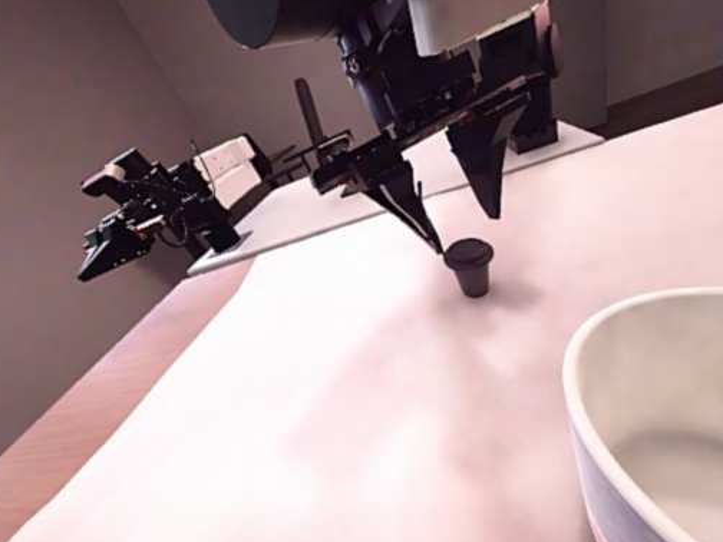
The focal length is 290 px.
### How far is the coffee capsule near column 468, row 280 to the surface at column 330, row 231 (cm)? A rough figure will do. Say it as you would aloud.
Thirty centimetres.

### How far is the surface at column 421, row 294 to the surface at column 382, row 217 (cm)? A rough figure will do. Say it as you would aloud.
Twenty-one centimetres.

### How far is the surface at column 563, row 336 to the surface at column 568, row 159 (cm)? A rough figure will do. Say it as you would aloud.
Twenty-eight centimetres.

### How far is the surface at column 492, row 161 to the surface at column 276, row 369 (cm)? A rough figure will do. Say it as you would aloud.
Twenty-five centimetres.

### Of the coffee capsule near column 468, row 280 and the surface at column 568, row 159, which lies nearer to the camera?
The coffee capsule near column 468, row 280.

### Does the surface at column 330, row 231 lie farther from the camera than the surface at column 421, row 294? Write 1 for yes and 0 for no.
1

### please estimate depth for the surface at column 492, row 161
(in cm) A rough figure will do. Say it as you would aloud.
Twenty centimetres.

